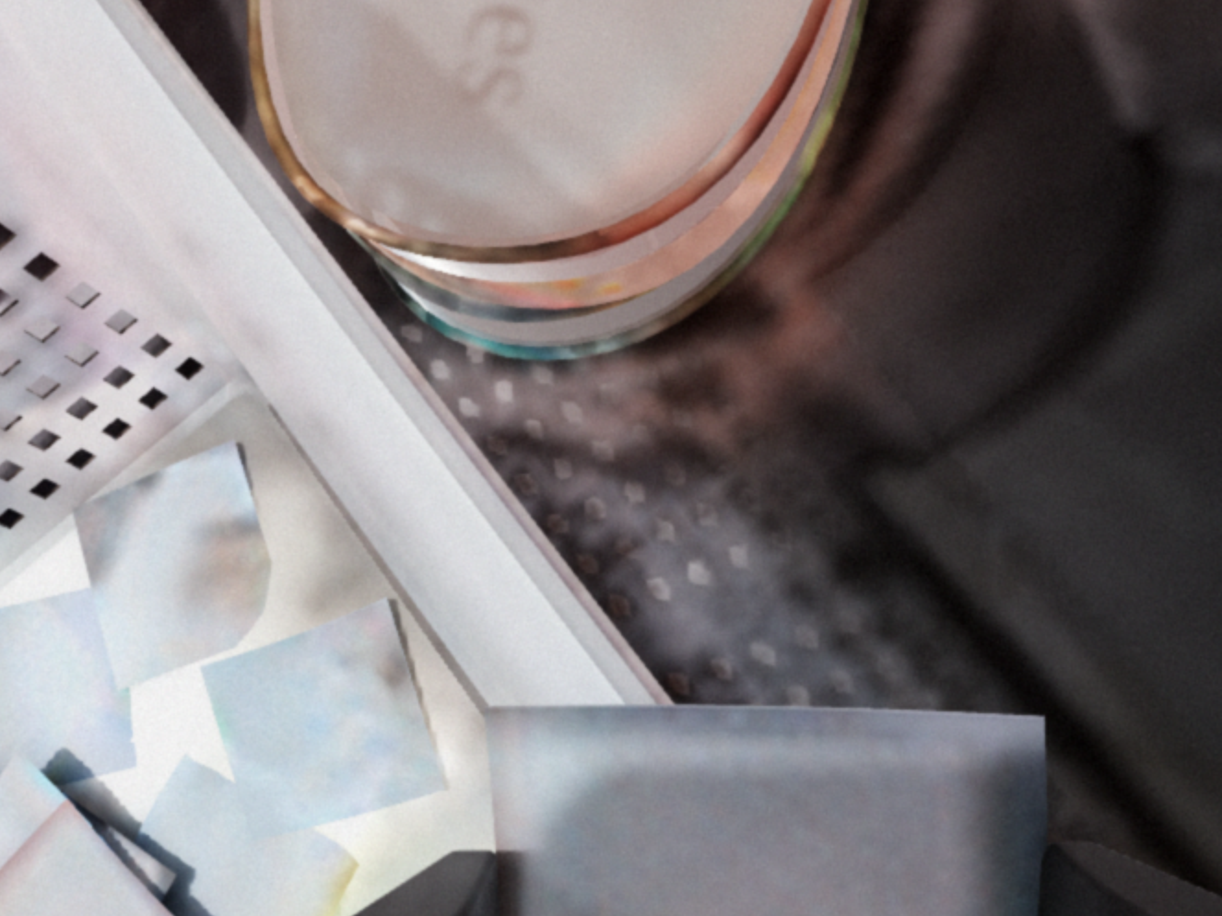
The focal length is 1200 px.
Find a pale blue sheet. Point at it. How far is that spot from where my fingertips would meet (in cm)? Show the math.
Where the fingertips would meet: pixel (755, 904), depth ≈ 10.8 cm
Pale blue sheet: pixel (330, 732), depth ≈ 28.9 cm
Ahead = object depth − fingertip depth = 28.9 − 10.8 = 18.1 cm
Right of the fingertips ≈ -8.6 cm
Down from the fingertips ≈ 0.7 cm
Total distance = √(ahead² + right² + down²) = √(18.1² + (-8.6)² + 0.7²) = 20.1 cm
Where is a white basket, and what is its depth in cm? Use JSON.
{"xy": [6, 59], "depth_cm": 22.0}
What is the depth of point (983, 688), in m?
0.266
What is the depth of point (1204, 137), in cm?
27.3
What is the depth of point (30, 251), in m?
0.254
